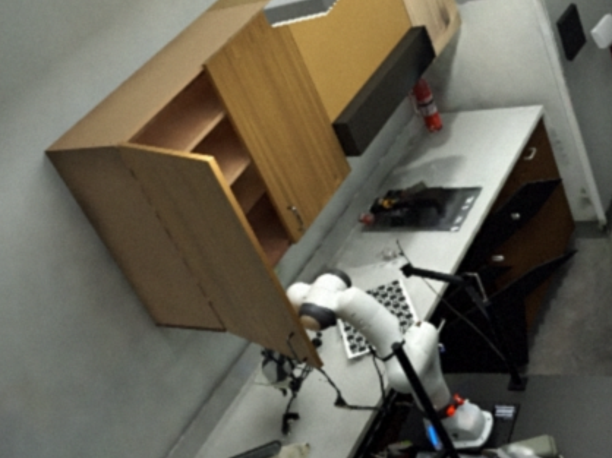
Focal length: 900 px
Report the depth value at the surface at x=325, y=296. Use a full sentence. -> In this image, the depth of the surface at x=325, y=296 is roughly 2.77 m.
How far from the surface at x=281, y=315 is the wooden cabinet door at x=223, y=243? Use a full sentence. -> The actual distance between the wooden cabinet door at x=223, y=243 and the surface at x=281, y=315 is close to 0.27 m.
How far away from the viewer does the surface at x=183, y=29 sit? Use a full sentence. -> The surface at x=183, y=29 has a depth from the camera of 3.33 m.
The surface at x=352, y=332 and the wooden cabinet door at x=223, y=243: which one is nearer to the camera? Use a full sentence. -> Of the surface at x=352, y=332 and the wooden cabinet door at x=223, y=243, the camera is closer to the wooden cabinet door at x=223, y=243.
Estimate the camera's range to the surface at x=514, y=147. Use a full sentence. -> The surface at x=514, y=147 lies at roughly 4.20 m from the camera.
Work out how far the surface at x=325, y=296 is from the surface at x=243, y=400. Use a full sentence. -> The distance of the surface at x=325, y=296 from the surface at x=243, y=400 is about 0.93 m.
